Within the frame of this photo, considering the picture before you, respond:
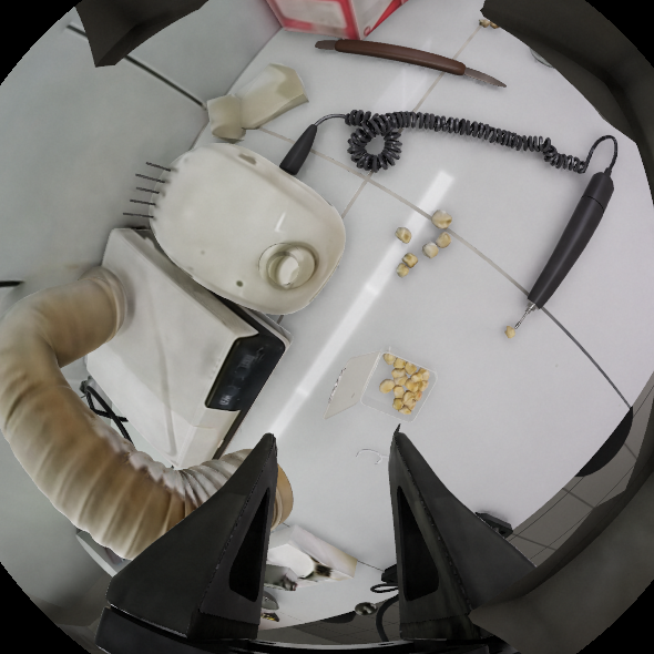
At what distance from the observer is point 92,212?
0.183 metres

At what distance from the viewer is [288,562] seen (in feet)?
0.976

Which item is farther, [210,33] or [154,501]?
[210,33]

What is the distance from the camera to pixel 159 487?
0.102 m

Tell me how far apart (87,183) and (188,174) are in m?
0.115

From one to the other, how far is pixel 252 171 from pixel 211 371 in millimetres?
152

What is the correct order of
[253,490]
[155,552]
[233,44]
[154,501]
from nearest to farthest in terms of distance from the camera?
[155,552] → [253,490] → [154,501] → [233,44]

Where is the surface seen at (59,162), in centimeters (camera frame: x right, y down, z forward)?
(-21.0, -12.6, 12.1)

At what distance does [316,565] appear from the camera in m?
0.287

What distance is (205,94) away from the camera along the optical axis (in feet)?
0.661

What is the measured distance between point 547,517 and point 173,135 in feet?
6.710

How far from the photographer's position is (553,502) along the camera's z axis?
96.6 cm

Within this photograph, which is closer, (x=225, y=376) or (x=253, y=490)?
(x=253, y=490)

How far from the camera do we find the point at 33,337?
0.105 meters

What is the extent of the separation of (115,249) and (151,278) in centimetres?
6.3

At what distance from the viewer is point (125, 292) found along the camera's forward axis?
21.7cm

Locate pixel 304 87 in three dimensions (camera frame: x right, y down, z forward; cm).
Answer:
(-2.4, -23.1, 20.3)
